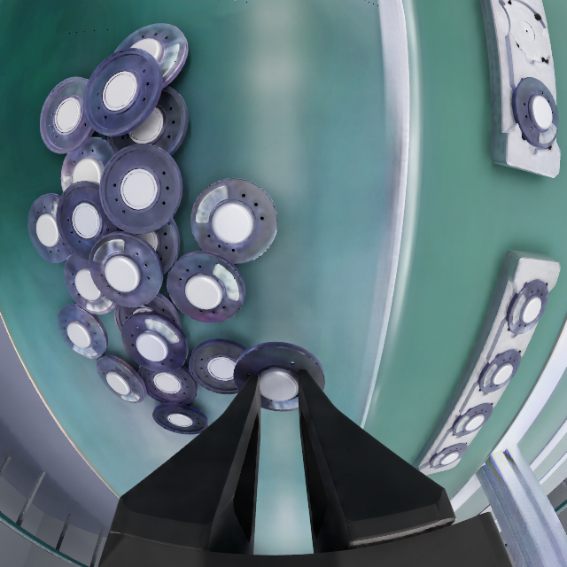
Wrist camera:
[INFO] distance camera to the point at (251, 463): 8.7 cm
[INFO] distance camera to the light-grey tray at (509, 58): 7.8 cm
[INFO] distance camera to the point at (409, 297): 14.1 cm
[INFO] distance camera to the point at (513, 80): 8.1 cm
